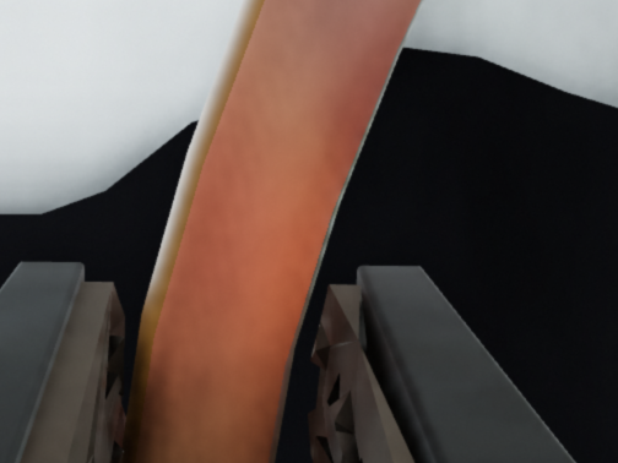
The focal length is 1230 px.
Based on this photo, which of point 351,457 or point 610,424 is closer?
point 351,457

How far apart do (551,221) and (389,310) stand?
5.0 centimetres

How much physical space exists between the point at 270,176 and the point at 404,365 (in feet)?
0.039

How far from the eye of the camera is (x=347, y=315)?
0.232ft

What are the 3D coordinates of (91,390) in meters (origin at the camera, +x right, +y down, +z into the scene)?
(-0.011, 0.008, 0.060)

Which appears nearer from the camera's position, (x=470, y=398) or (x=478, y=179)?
(x=470, y=398)

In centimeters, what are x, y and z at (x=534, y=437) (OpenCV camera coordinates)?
(1.0, 0.9, 5.3)

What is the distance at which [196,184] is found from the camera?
0.065m

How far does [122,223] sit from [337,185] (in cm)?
5.5

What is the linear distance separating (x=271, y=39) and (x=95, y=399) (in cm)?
2.0

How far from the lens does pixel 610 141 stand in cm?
11.6

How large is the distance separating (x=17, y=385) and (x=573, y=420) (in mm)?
75

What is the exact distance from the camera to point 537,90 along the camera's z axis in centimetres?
11.3

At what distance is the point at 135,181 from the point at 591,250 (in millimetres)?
43

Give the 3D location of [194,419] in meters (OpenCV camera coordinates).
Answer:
(-0.006, 0.010, 0.066)

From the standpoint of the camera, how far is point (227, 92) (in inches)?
2.54

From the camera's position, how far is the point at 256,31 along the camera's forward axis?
2.50 inches

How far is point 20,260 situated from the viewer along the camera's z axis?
11.6cm

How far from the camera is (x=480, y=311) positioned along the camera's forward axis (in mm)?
116

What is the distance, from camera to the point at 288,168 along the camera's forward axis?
0.064 metres
